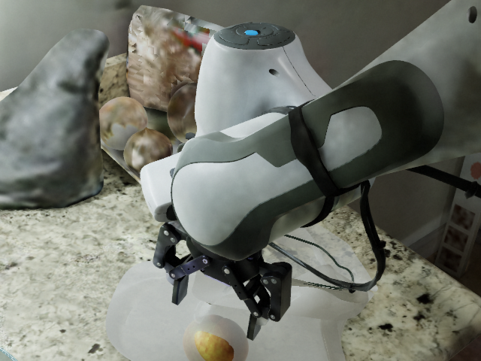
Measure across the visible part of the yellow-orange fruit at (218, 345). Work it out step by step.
Actual size ≈ 3.8 cm
Edge pixels: (196, 345), (231, 345)
Size in the image = 231 − 196 = 35 px
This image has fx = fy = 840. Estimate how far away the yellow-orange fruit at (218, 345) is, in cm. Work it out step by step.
Depth = focal length × actual size ÷ size in the image = 840 × 3.8 ÷ 35 = 91.2 cm
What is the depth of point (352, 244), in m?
1.149
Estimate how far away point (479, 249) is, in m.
2.618
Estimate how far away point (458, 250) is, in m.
2.453
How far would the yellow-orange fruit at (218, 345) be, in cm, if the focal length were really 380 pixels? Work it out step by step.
Depth = focal length × actual size ÷ size in the image = 380 × 3.8 ÷ 35 = 41.3 cm
